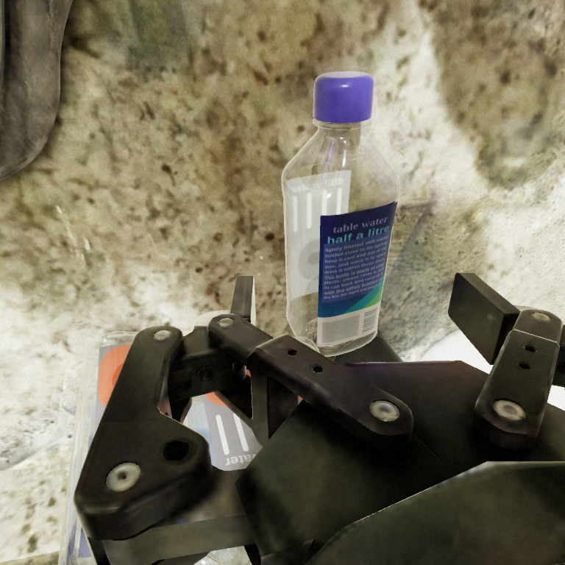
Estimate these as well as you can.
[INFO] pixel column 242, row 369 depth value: 11.9 cm
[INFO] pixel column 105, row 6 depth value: 16.8 cm
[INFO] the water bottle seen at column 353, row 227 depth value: 20.7 cm
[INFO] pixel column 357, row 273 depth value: 22.8 cm
